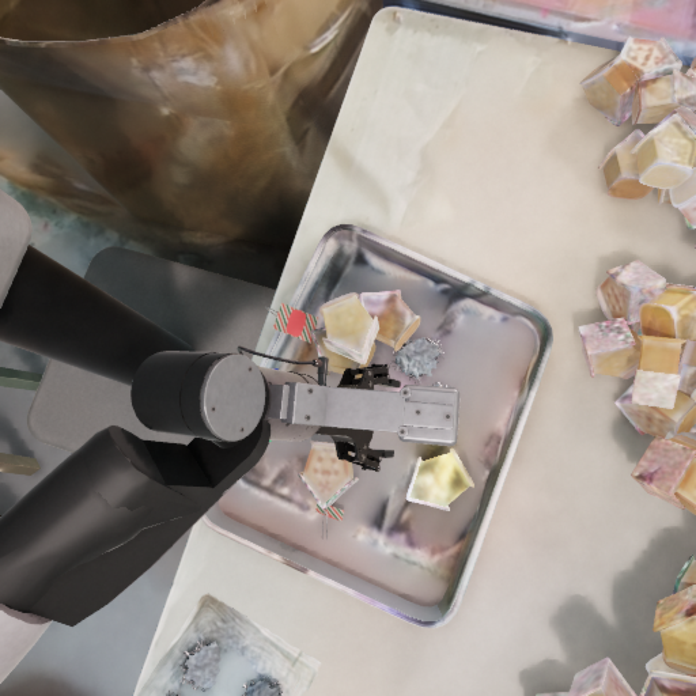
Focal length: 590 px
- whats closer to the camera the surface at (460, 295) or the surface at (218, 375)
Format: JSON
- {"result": "surface at (218, 375)"}
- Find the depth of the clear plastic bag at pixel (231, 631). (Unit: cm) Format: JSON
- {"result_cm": 73.6}
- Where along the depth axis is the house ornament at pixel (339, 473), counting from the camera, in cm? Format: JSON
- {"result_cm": 72.3}
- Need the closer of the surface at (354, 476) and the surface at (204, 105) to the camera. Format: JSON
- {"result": "surface at (354, 476)"}
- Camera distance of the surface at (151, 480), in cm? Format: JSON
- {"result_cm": 38.0}
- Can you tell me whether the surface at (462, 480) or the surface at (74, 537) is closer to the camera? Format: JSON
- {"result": "surface at (74, 537)"}
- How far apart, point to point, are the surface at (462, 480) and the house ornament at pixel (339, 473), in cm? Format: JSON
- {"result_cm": 14.8}
